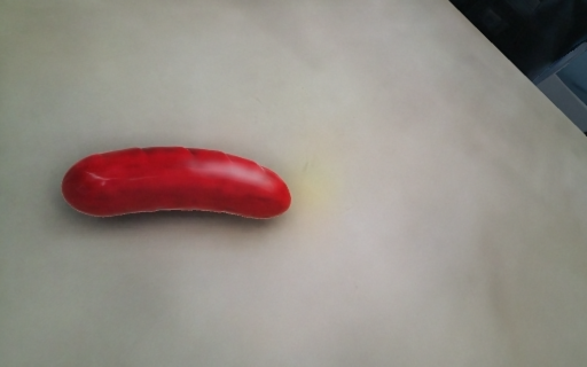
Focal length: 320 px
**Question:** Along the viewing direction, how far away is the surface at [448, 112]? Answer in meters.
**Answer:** Approx. 0.319 m.

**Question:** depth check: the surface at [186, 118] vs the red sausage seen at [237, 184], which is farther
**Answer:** The surface at [186, 118].

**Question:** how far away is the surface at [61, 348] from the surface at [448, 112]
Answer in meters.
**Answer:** Approx. 0.337 m.

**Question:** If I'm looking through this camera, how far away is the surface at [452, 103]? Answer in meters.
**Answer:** Approx. 0.331 m.

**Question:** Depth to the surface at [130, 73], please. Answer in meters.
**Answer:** Approx. 0.177 m.

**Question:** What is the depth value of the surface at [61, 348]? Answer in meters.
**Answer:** Approx. 0.113 m.

